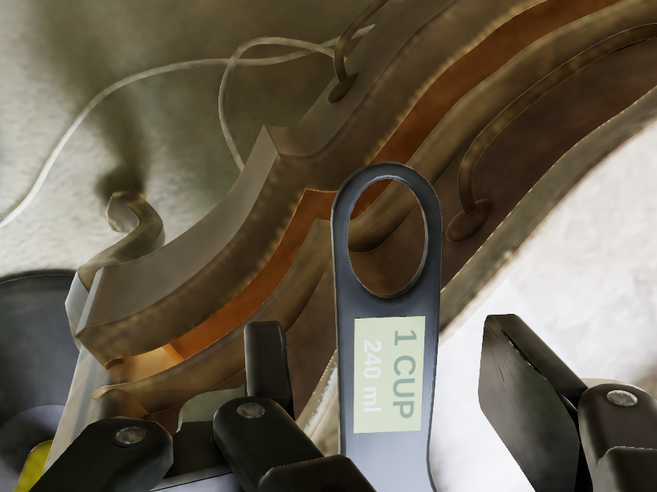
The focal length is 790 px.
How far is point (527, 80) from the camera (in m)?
0.306
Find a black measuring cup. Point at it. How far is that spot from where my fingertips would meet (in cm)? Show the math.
Where the fingertips would meet: pixel (375, 358), depth ~ 17.2 cm
Black measuring cup: pixel (400, 384), depth ~ 16.8 cm
Ahead = object depth - fingertip depth = 16.8 - 17.2 = -0.4 cm
Right of the fingertips ~ 0.5 cm
Down from the fingertips ~ 0.5 cm
Distance = sqrt(ahead**2 + right**2 + down**2) = sqrt((-0.4)**2 + 0.5**2 + 0.5**2) = 0.8 cm
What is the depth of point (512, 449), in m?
0.154
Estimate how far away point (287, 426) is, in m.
0.117
